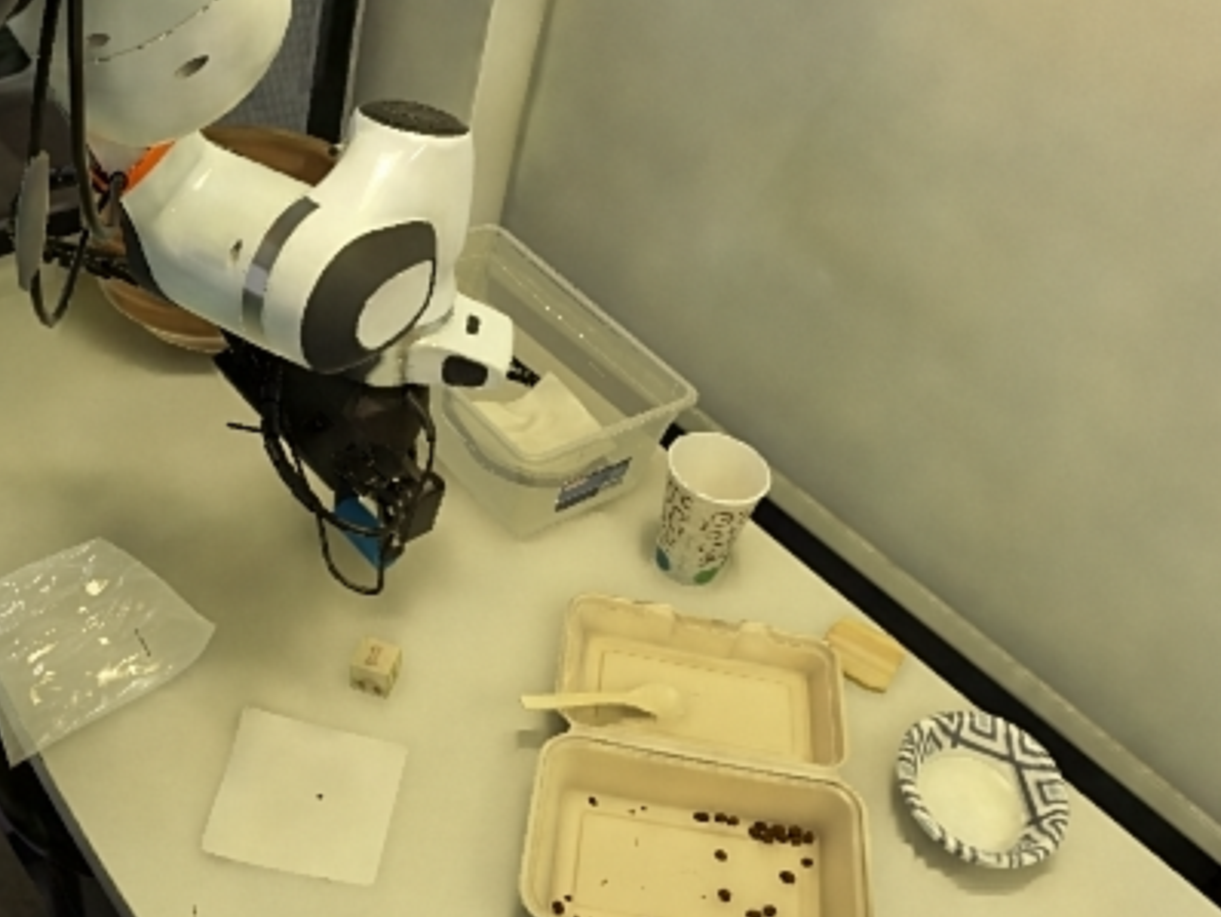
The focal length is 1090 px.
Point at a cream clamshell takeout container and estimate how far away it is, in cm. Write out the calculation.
Location: (661, 872)
Opposite edges: (537, 758), (867, 809)
Size in the image = √((867 − 537)² + (809 − 758)²) = 334 px
Real size ≈ 24.4 cm
Depth = focal length × real size ÷ size in the image = 1090 × 24.4 ÷ 334 = 79.6 cm
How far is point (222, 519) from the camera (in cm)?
84.1
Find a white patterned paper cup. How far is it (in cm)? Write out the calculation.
Location: (716, 492)
Opposite edges: (659, 568), (736, 440)
Size in the image = √((736 − 659)² + (568 − 440)²) = 149 px
Real size ≈ 13.0 cm
Depth = focal length × real size ÷ size in the image = 1090 × 13.0 ÷ 149 = 95.1 cm
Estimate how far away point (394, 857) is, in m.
0.68
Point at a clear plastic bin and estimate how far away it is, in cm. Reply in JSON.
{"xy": [507, 286], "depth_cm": 108.8}
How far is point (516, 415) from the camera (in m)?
1.04
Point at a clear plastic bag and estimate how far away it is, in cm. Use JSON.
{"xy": [111, 639], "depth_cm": 69.1}
